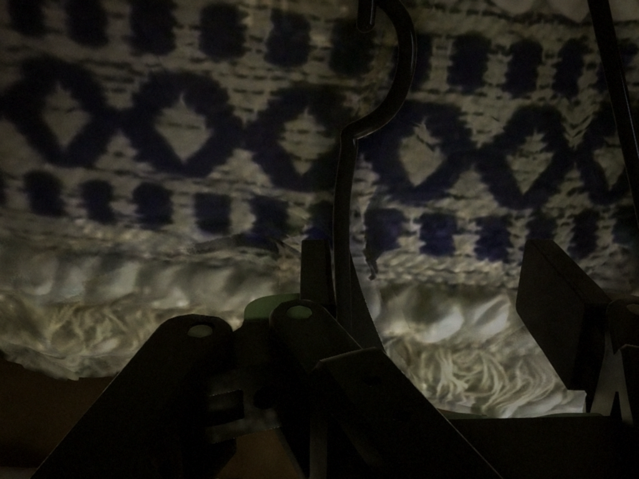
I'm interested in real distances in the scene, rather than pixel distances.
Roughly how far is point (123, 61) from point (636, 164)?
0.184 meters

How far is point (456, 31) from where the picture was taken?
0.221m

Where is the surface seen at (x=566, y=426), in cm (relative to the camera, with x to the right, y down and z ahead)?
(3.7, 2.8, 9.7)

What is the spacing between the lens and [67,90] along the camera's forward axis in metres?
0.228

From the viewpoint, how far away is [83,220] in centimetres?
25.0

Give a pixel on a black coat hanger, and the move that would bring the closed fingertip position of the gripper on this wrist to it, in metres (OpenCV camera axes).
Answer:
(352, 306), offset (-0.015, 0.017, 0.071)

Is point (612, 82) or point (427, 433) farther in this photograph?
point (612, 82)

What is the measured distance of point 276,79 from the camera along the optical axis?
0.224 metres

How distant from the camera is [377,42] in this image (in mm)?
219

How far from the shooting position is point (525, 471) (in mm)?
87

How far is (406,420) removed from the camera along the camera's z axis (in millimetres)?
89

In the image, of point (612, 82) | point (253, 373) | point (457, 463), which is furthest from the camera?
point (612, 82)

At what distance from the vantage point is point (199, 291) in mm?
262

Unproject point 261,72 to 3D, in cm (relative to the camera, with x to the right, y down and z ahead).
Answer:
(-2.0, -5.8, 22.2)

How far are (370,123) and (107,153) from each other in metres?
0.098

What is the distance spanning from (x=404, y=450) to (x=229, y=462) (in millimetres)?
386

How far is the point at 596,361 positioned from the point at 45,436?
15.88 inches

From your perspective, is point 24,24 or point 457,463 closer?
point 457,463
